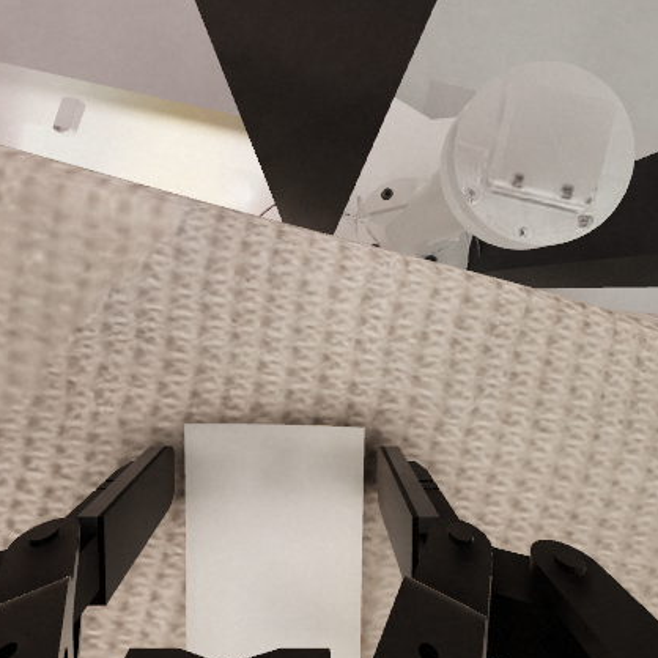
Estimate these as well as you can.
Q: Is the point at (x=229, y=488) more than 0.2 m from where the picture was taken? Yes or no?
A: No
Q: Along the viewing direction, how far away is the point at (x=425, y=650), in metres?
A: 0.048 m
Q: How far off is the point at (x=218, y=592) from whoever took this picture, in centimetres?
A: 12.0 cm
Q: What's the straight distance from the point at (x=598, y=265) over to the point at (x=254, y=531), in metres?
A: 0.582 m
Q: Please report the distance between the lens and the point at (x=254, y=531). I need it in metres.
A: 0.118 m
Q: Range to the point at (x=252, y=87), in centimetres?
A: 24.1 cm
